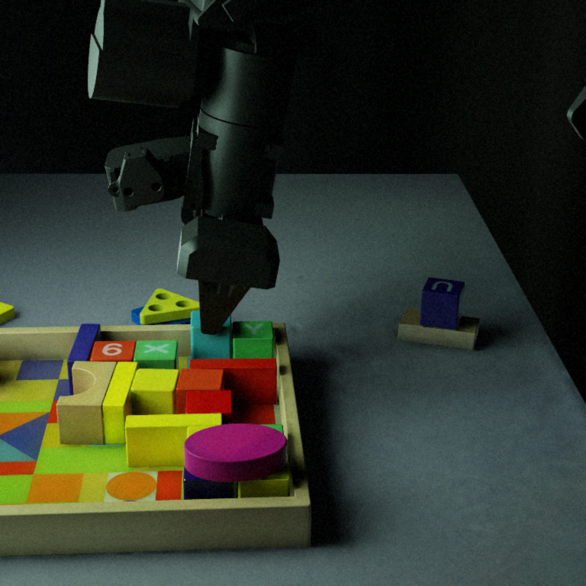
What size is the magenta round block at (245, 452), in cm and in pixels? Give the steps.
Physical size ≈ 5.8 cm
Edges: (184, 452), (286, 452)
Apparent size = 286 - 184 = 102 px
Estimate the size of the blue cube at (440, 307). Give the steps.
Physical size ≈ 4.0 cm
Edges: (438, 327), (444, 279)
Apparent size = √((444 - 438)² + (327 - 279)²) = 48 px
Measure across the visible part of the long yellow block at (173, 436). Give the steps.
Physical size ≈ 3.2 cm
Edges: (173, 414), (174, 466)
Apparent size = √((174 - 173)² + (466 - 414)²) = 52 px
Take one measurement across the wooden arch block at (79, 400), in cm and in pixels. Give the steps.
Physical size ≈ 3.0 cm
Edges: (58, 398), (102, 404)
Apparent size = √((102 - 58)² + (404 - 398)²) = 44 px
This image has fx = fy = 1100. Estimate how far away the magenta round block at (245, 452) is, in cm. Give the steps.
Depth = focal length · physical size / apparent size = 1100 · 5.8 / 102 = 62.5 cm
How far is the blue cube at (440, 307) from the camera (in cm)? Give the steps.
Depth = focal length · physical size / apparent size = 1100 · 4.0 / 48 = 91.7 cm
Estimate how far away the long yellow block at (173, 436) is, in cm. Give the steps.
Depth = focal length · physical size / apparent size = 1100 · 3.2 / 52 = 67.7 cm
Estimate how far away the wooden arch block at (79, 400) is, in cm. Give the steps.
Depth = focal length · physical size / apparent size = 1100 · 3.0 / 44 = 75.0 cm
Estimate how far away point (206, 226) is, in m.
0.68
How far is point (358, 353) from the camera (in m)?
0.84
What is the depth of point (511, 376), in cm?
80.7
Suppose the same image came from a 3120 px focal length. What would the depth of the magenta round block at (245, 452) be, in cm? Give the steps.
Depth = focal length · physical size / apparent size = 3120 · 5.8 / 102 = 177.4 cm
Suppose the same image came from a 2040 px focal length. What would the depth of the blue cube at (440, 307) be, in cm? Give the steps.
Depth = focal length · physical size / apparent size = 2040 · 4.0 / 48 = 170.0 cm
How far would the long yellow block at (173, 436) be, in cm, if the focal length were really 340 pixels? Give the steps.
Depth = focal length · physical size / apparent size = 340 · 3.2 / 52 = 20.9 cm
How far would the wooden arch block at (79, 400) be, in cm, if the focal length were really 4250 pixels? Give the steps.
Depth = focal length · physical size / apparent size = 4250 · 3.0 / 44 = 289.8 cm
